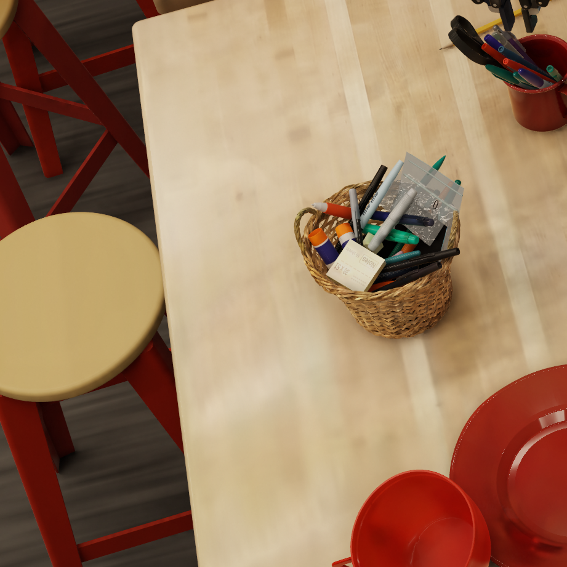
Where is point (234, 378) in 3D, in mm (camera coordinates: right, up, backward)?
(-55, -108, -2219)

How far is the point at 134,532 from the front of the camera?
117.25 inches

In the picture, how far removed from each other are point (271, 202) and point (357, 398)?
31.6 centimetres

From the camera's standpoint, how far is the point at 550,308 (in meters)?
2.17

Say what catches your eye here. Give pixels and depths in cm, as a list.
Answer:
- red container (426, 549): 201.4 cm
- stool (102, 274): 278.0 cm
- grey marker (384, 233): 213.5 cm

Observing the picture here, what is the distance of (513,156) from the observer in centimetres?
231.6

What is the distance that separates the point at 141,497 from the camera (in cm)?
329.0

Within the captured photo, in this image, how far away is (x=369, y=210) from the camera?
7.114ft

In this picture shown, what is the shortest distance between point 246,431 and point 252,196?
0.34 meters

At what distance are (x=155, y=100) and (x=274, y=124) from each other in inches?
6.85

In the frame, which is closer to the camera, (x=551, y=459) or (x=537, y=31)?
(x=551, y=459)

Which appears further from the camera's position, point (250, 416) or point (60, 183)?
point (60, 183)

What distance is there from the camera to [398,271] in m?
2.13

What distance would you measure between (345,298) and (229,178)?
0.35m

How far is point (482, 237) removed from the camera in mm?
2255

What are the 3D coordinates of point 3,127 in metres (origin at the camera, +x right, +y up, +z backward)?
(-0.541, 0.302, -3.775)

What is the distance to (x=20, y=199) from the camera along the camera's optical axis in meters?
3.32

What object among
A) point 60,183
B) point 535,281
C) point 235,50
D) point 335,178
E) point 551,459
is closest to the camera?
point 551,459
